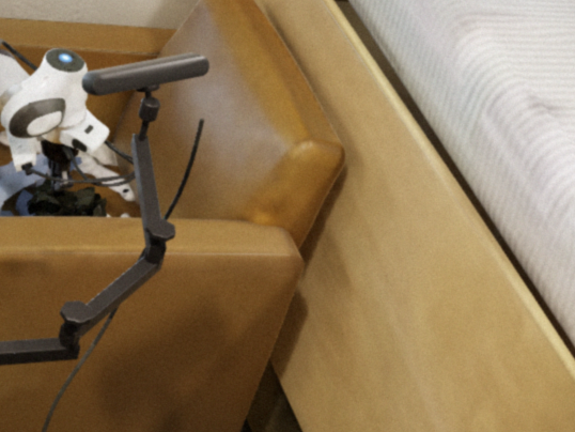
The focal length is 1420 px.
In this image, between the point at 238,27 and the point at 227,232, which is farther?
the point at 238,27

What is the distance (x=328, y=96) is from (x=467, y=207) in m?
0.539

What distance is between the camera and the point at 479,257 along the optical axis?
2.356m

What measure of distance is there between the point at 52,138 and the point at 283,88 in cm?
46.7

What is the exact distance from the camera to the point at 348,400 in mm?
2767

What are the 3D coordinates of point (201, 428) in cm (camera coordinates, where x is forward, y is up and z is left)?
(290.9, -43.4, 17.6)

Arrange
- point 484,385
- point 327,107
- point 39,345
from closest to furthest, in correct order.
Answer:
point 39,345, point 484,385, point 327,107

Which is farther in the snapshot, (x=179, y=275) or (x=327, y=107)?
(x=327, y=107)

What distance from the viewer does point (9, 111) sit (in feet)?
8.123

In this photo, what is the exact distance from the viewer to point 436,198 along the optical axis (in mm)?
2475

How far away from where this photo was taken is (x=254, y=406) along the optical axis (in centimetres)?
322.7

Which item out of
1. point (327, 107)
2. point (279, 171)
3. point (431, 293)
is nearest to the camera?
point (431, 293)

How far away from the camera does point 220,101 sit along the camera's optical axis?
2831 mm

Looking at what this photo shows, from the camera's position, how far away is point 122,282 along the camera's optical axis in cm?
167.7

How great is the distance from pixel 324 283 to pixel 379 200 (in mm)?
281

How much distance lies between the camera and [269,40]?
9.581 feet

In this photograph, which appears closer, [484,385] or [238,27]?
[484,385]

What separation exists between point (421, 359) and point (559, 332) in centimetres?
29.8

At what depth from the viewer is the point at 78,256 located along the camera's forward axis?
8.159 ft

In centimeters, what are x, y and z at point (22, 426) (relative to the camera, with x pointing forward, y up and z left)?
(272.0, -40.2, 50.7)

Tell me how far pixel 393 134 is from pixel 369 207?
164 mm

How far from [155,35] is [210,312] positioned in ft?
2.480

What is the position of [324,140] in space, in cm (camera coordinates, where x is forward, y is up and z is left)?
(266.8, 14.1, -6.9)
